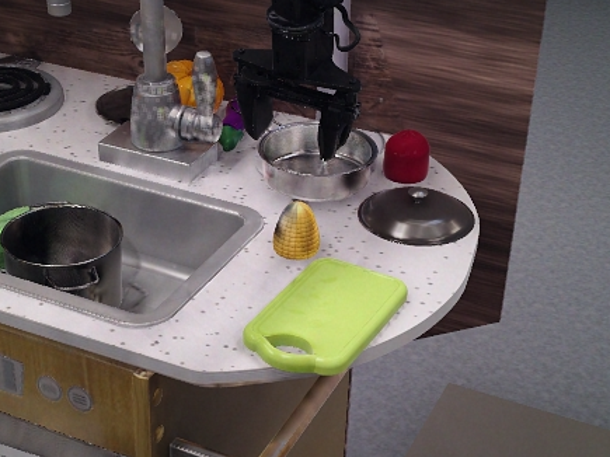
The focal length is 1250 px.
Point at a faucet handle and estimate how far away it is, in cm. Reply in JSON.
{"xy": [208, 121], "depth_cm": 104.7}
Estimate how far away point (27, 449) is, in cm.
96.4
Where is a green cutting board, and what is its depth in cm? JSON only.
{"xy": [320, 323], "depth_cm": 86.4}
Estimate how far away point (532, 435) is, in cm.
163.4
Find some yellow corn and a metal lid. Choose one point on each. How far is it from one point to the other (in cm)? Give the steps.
Yellow corn: at (296, 222), depth ~ 94.2 cm
Metal lid: at (421, 227), depth ~ 97.8 cm
Offset in the image plane ~ 10.0 cm
Depth offset = 97.8 - 94.2 = 3.6 cm
Distance = sqrt(offset in the image plane**2 + depth offset**2) = sqrt(10.0**2 + 3.6**2) = 10.6 cm
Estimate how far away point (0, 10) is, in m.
1.276
